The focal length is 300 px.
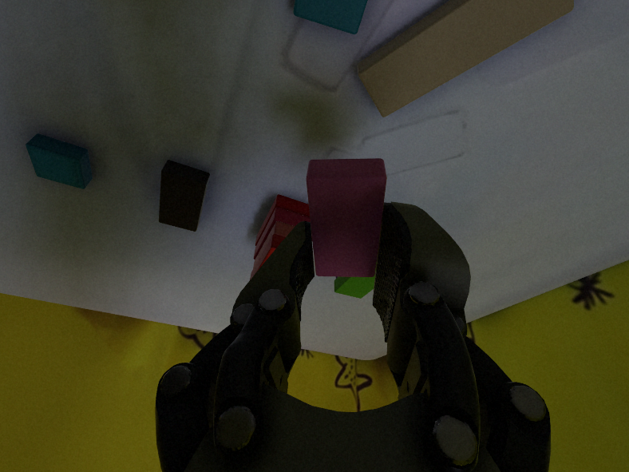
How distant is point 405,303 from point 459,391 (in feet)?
0.083

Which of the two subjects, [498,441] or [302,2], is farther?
[302,2]

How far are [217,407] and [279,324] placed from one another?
1.03 inches

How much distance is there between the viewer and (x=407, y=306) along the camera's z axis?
0.081 metres

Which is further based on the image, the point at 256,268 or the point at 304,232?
the point at 256,268

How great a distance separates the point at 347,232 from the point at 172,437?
86mm

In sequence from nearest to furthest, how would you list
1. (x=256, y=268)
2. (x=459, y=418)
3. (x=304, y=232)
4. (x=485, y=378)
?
(x=459, y=418) → (x=485, y=378) → (x=304, y=232) → (x=256, y=268)

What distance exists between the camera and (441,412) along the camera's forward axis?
0.199ft

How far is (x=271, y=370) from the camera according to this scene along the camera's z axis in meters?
0.077

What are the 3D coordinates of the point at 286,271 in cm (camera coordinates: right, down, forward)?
(-1.0, 1.2, 10.6)

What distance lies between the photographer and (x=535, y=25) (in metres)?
0.128

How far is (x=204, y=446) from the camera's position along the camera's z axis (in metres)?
0.064

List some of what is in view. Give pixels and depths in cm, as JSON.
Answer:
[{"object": "crimson block", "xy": [290, 220], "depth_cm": 22.1}, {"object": "pink block", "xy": [346, 212], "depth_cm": 11.7}, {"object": "dark brown block", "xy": [175, 184], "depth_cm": 21.0}, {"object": "teal block", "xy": [57, 162], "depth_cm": 19.9}, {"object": "beige block", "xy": [407, 76], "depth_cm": 14.7}]

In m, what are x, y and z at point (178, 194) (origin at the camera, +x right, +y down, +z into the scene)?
(-0.099, -0.030, 0.218)

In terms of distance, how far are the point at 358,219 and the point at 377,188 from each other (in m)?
0.016

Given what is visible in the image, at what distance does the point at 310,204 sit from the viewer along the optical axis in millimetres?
115

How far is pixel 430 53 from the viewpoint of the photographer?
138 millimetres

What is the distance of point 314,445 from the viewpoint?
6.3 centimetres
